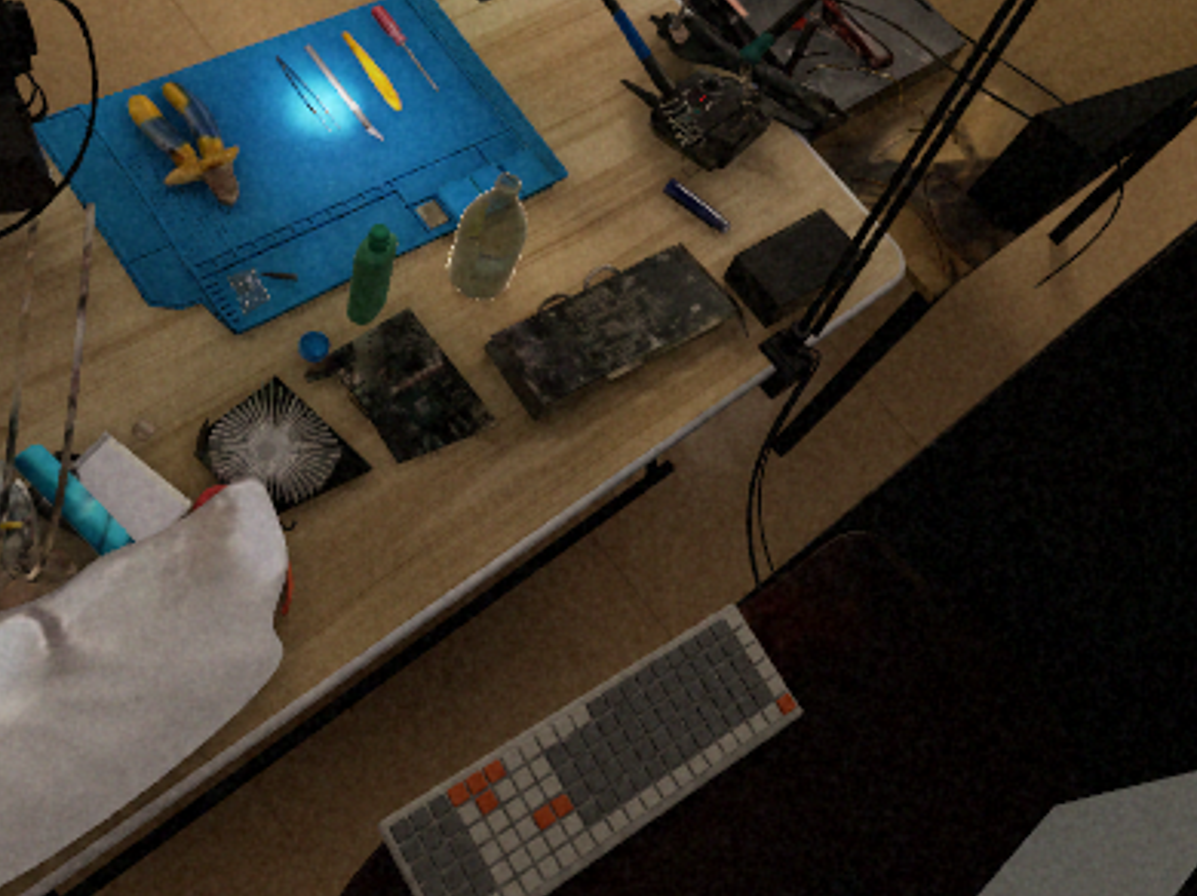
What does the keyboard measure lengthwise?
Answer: Estimated 40.3 cm.
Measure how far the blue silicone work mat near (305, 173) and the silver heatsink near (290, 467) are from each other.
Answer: 33.2 cm or so.
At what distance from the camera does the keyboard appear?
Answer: Around 120.5 cm.
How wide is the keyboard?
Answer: Maybe 13.1 cm.
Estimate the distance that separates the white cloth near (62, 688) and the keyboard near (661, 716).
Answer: I'd say 53.5 cm.
